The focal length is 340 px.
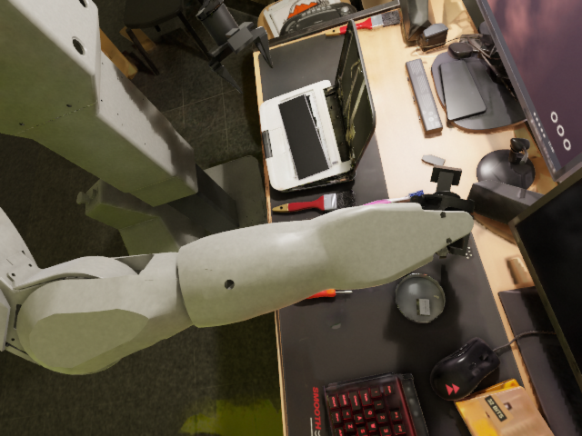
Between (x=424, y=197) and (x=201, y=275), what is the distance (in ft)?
0.924

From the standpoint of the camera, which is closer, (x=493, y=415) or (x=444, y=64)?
(x=493, y=415)

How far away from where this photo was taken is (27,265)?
371mm

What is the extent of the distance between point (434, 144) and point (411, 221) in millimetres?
454

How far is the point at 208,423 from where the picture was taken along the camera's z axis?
4.423 feet

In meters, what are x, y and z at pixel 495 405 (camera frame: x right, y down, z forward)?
(0.328, 0.302, 0.543)

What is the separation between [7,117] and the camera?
2.007 ft

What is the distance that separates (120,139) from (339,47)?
1.975 ft

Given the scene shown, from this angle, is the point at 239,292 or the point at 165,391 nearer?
the point at 239,292

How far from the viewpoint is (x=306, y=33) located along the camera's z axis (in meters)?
0.942

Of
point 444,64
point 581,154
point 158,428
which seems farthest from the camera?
point 158,428

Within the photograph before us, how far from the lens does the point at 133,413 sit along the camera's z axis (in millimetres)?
1438

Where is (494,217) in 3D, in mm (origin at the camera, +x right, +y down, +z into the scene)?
(389, -1, 646)

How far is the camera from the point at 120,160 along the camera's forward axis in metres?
0.782

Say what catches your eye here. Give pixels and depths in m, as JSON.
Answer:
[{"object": "laptop shell", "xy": [346, 115], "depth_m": 0.789}, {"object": "shallow round container", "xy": [409, 287], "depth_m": 0.660}, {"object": "red handled paint brush", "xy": [395, 20], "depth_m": 0.880}, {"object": "black computer mouse", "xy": [462, 365], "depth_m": 0.559}]

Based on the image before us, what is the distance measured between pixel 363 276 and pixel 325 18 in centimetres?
103.2

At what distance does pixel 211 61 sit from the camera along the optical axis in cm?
72.2

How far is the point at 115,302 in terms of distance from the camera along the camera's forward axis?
0.330m
